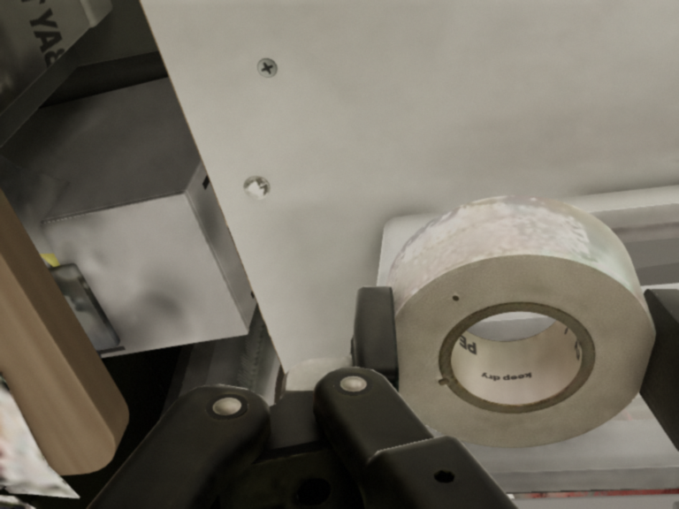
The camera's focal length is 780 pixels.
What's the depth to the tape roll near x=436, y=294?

15.0 cm

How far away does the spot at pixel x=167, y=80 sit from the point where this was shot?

118.1 cm

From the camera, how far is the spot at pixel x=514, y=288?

14.7 cm

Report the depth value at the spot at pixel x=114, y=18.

114.0 cm

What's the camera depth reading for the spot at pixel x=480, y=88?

26.8 cm

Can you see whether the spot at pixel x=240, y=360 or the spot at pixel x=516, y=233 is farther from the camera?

the spot at pixel x=240, y=360

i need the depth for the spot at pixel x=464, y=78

26.6 cm

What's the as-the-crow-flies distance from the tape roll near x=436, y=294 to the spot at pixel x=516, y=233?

1.9 cm

